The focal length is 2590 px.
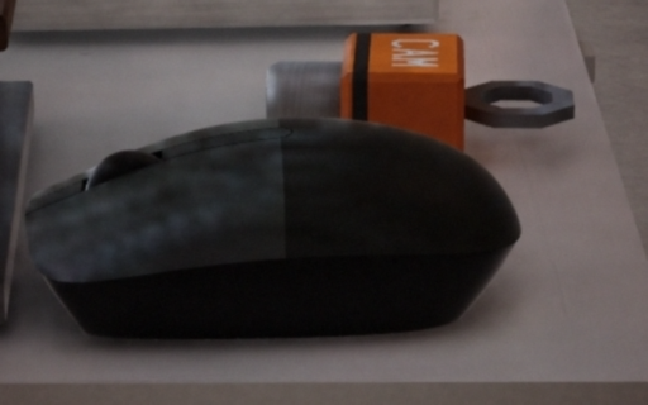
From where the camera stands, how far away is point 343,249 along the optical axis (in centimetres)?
56.2

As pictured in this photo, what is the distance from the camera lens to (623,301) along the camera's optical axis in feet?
1.949

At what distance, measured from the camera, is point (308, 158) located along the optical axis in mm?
570

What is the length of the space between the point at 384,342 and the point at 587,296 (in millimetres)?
54

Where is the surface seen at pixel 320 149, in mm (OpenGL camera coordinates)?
(-1, 12, -574)

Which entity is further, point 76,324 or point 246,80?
point 246,80

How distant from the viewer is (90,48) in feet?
2.589

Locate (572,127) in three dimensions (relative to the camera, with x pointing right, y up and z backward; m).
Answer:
(0.069, 0.021, -0.715)

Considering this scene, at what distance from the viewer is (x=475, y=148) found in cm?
69.8

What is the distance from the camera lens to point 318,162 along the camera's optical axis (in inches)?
22.41

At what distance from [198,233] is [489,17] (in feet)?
0.923

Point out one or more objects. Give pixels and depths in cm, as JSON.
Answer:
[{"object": "black mouse", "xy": [425, 213], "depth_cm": 56.6}]

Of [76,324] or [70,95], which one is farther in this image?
[70,95]

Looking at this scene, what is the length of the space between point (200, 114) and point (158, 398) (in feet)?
0.612

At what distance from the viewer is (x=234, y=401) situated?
55.3 centimetres

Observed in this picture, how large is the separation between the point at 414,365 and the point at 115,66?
0.239 m

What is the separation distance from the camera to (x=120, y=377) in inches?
21.83
